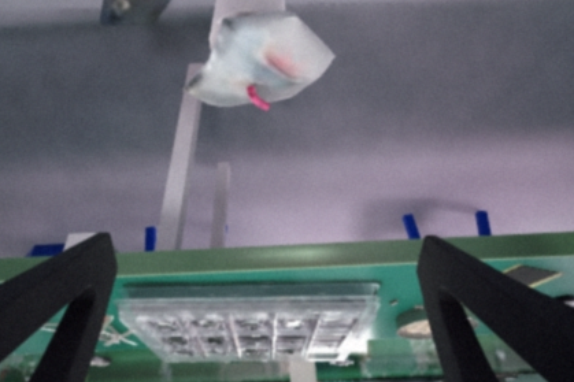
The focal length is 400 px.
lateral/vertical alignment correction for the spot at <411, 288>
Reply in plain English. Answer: That's 171 mm right and 301 mm down.
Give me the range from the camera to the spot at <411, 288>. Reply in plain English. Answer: The camera is 496 mm from the spot at <411, 288>.
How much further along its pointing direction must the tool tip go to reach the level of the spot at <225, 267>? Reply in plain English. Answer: 240 mm forward.
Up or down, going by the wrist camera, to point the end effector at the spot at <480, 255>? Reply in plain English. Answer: Down, in its own frame.
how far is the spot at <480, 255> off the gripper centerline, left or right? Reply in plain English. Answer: 226 mm right, roughly.
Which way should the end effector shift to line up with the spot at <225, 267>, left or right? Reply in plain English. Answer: Left, that's it.
